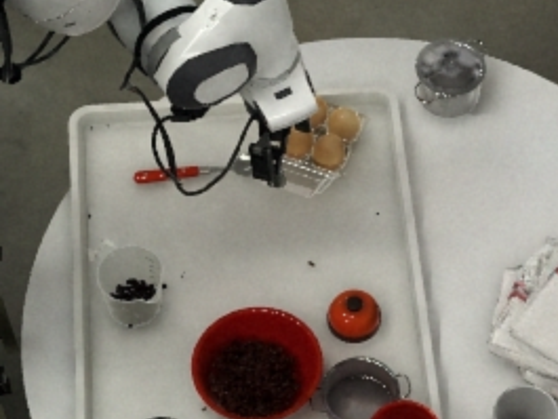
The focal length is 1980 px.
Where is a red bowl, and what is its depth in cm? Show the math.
Location: (300, 333)
Endpoints: (192, 365), (322, 365)
Size in the image = 322 - 192 = 130 px
Actual size ≈ 16.1 cm
Distance from the camera = focal length · actual size / size in the image = 1980 · 16.1 / 130 = 245.2 cm
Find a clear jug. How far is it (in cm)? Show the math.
Location: (121, 264)
Endpoints: (117, 244), (150, 321)
Size in the image = √((150 - 117)² + (321 - 244)²) = 84 px
Actual size ≈ 10.9 cm
Distance from the camera = focal length · actual size / size in the image = 1980 · 10.9 / 84 = 256.9 cm
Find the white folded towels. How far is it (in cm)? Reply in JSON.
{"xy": [542, 367], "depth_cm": 252.9}
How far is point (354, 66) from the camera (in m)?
2.83
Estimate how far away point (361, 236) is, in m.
2.66
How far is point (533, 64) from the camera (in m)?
3.76
